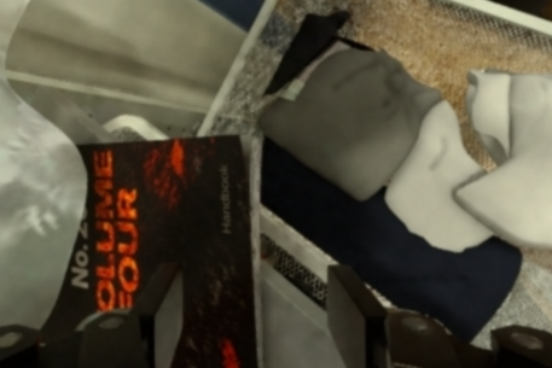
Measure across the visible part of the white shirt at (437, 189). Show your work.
Real span ≈ 13.1 cm
Edge pixels: (414, 146), (469, 247)
Span in pixels = √((469 − 414)² + (247 − 146)²) = 115 px
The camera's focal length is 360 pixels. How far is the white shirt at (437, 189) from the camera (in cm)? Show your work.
Distance from the camera = focal length × real span / span in pixels = 360 × 13.1 / 115 = 41.0 cm
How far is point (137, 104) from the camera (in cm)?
38.2
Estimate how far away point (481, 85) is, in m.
0.368
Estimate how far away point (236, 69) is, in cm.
45.3
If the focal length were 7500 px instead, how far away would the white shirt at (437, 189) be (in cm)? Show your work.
Distance from the camera = focal length × real span / span in pixels = 7500 × 13.1 / 115 = 854.3 cm
